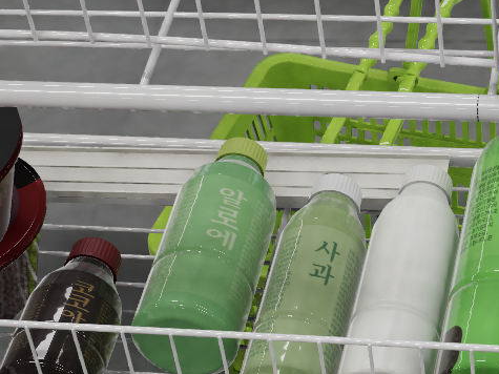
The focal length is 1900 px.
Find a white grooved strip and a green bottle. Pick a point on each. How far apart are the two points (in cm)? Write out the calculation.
White grooved strip: pixel (117, 201), depth ≈ 121.2 cm
Green bottle: pixel (207, 249), depth ≈ 108.9 cm
Offset across the image ≈ 7.5 cm
Depth offset = 121.2 - 108.9 = 12.3 cm
Straight-line distance = sqrt(offset across the image^2 + depth offset^2) = sqrt(7.5^2 + 12.3^2) = 14.4 cm
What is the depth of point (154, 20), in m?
1.974
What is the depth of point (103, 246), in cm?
112.7
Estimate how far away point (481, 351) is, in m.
0.972
